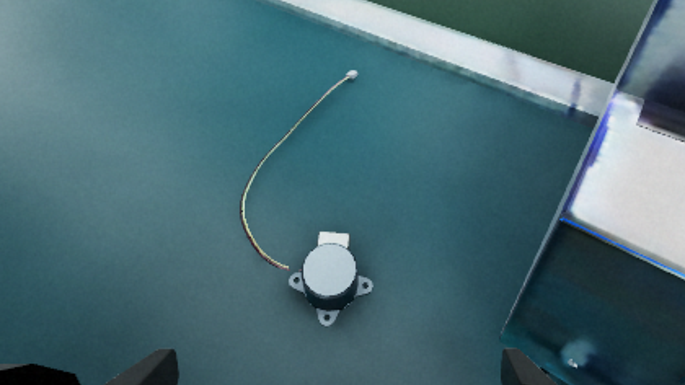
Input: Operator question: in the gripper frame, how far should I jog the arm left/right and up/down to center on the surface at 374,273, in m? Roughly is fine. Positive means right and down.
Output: (0.01, 0.02)
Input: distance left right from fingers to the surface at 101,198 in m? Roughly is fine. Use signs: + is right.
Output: -0.14
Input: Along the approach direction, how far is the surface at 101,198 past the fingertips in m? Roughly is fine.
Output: 0.11
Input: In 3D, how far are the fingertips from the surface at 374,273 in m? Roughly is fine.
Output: 0.08
